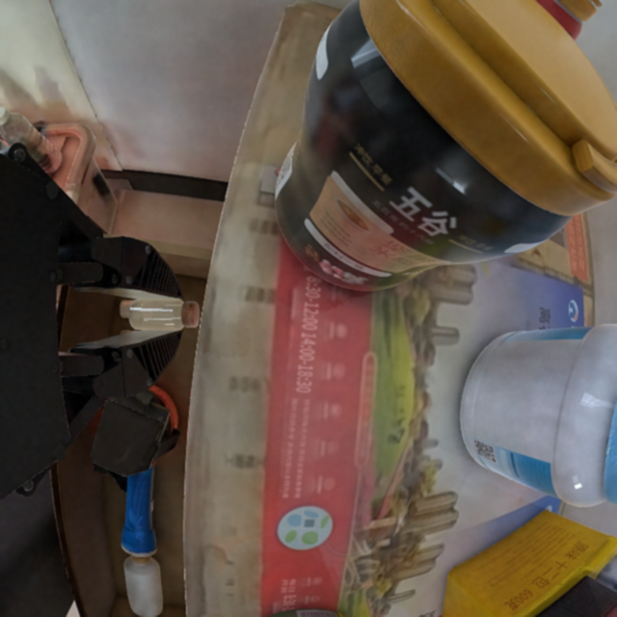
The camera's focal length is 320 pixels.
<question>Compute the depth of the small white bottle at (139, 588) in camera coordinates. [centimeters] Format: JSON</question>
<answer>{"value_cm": 25.5}</answer>
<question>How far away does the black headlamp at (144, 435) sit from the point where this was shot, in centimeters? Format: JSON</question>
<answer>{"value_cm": 25.3}</answer>
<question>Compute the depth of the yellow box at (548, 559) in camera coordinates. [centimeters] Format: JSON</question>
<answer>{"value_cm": 19.7}</answer>
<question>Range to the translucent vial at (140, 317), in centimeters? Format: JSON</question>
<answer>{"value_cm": 16.6}</answer>
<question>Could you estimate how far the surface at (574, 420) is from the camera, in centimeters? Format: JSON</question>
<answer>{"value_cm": 13.8}</answer>
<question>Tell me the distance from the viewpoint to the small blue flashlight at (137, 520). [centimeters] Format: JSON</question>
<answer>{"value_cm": 28.3}</answer>
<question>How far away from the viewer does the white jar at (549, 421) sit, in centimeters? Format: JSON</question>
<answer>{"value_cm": 15.7}</answer>
